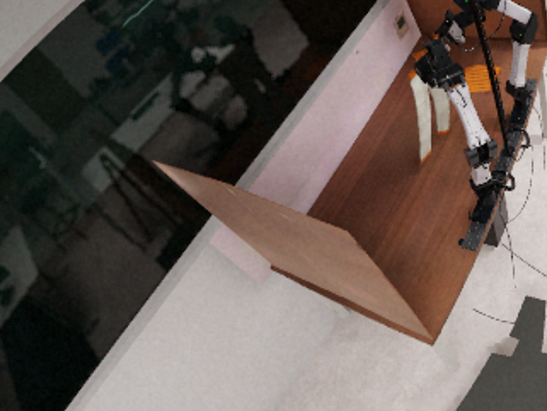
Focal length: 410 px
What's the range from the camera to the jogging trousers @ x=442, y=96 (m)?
Roughly 1.50 m.
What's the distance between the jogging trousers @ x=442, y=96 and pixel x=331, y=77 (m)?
Roughly 0.53 m.
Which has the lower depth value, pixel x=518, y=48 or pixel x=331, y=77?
Pixel x=518, y=48.
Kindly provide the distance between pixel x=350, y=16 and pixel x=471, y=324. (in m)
Roughly 1.67 m.
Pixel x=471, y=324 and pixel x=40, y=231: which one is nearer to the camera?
Pixel x=40, y=231.
